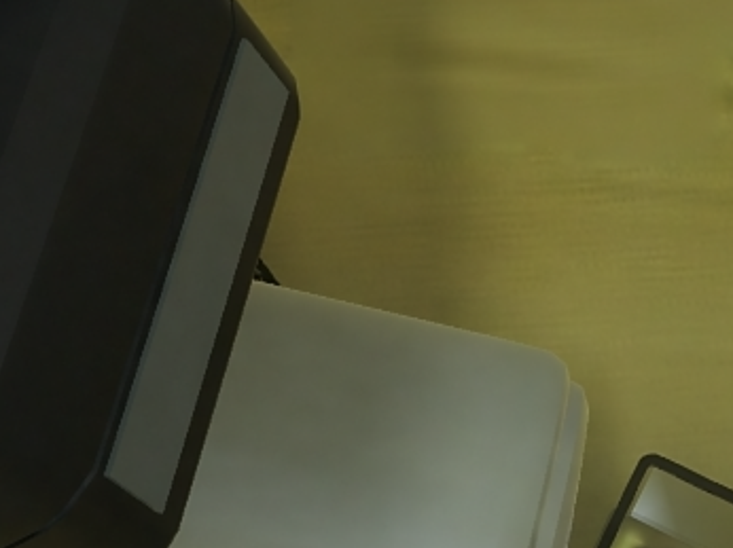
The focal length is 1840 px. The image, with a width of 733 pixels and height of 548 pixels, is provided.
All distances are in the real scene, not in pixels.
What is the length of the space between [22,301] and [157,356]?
0.037 ft

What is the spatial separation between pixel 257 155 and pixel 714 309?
0.166m

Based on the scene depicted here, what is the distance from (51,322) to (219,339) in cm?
1.7

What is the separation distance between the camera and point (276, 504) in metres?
0.184

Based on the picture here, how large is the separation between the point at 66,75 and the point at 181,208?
0.037 feet

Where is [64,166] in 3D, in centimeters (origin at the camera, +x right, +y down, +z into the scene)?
(-1.7, -0.6, 10.6)

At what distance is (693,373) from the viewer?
27.2cm

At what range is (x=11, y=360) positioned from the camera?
102 millimetres

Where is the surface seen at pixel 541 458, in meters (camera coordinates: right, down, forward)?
(0.018, 0.019, 0.187)

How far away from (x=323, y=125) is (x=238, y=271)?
0.167 meters

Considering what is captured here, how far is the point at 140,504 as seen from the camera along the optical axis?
0.112 metres

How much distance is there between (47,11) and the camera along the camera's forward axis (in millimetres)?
109

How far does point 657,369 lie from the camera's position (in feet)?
0.893

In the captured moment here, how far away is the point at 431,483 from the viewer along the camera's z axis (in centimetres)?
18.4

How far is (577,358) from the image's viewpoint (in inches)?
10.73

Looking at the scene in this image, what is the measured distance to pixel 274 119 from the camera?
0.402ft

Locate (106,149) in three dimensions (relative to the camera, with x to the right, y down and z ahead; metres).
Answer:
(-0.015, -0.007, 0.108)
